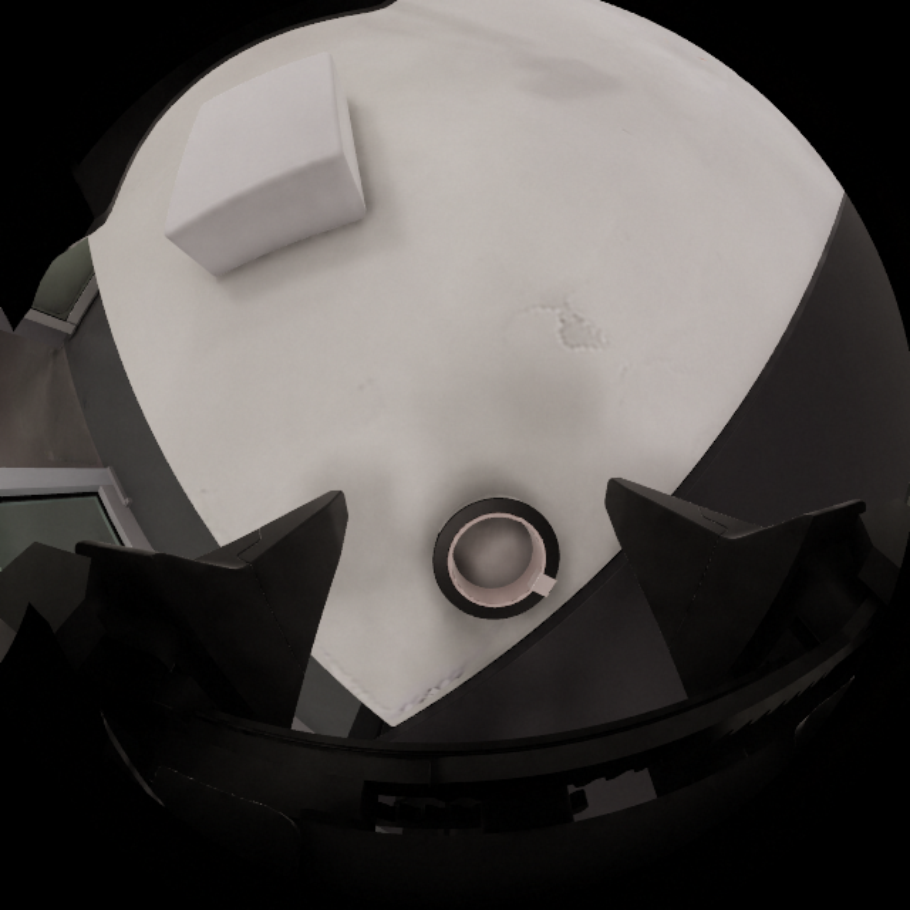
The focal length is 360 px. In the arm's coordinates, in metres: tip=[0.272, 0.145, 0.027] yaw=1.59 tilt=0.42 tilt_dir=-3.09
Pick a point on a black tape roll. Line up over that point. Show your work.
Black tape roll: at (447, 579)
Where the gripper would land: (472, 490)
Offset right in the picture ≈ -0.013 m
Offset up in the picture ≈ -0.036 m
Picture right, in the arm's axes = (cos(yaw), sin(yaw)) = (cos(1.59), sin(1.59)) = (-0.019, 1.000)
Picture up, in the arm's axes = (-sin(yaw), cos(yaw)) = (-1.000, -0.019)
Move = offset right × picture right + offset up × picture up = -0.013 × (-0.019, 1.000) + (-0.036) × (-1.000, -0.019) = (0.036, -0.012) m
Goal = tip + move = (0.272, 0.145) + (0.036, -0.012) = (0.308, 0.133) m
Length of the move = √(0.036² + (-0.012)²) = 0.038 m
Lined up already (within 0.02 m)? 0.038 ≥ 0.02, so no
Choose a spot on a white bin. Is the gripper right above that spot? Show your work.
White bin: at (263, 162)
Where the gripper would land: (472, 490)
Offset right in the picture ≈ -0.096 m
Offset up in the picture ≈ 0.162 m
Picture right, in the arm's axes = (cos(yaw), sin(yaw)) = (cos(1.59), sin(1.59)) = (-0.019, 1.000)
Picture up, in the arm's axes = (-sin(yaw), cos(yaw)) = (-1.000, -0.019)
Move = offset right × picture right + offset up × picture up = -0.096 × (-0.019, 1.000) + 0.162 × (-1.000, -0.019) = (-0.160, -0.099) m
Goal = tip + move = (0.272, 0.145) + (-0.160, -0.099) = (0.112, 0.046) m
Length of the move = √((-0.160)² + (-0.099)²) = 0.188 m
Lined up (within 0.02 m)? 0.188 ≥ 0.02, so no
